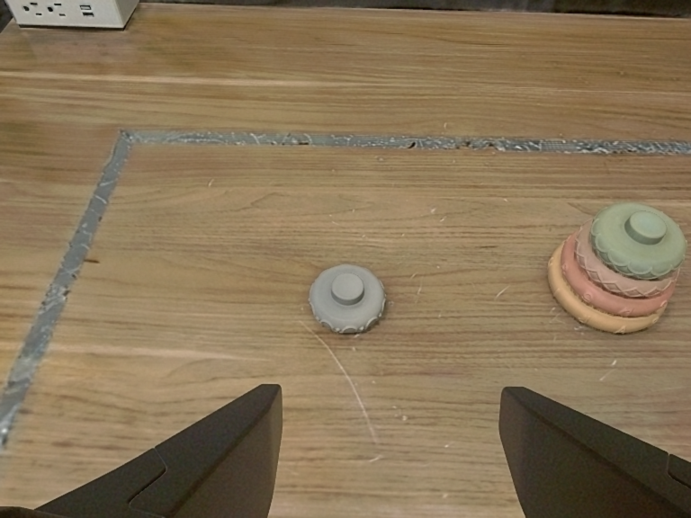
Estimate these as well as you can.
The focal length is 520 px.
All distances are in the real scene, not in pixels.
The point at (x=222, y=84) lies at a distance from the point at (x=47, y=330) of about 33 centimeters.
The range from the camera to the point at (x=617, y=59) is 63 centimeters.
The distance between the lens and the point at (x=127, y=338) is 40 centimeters.
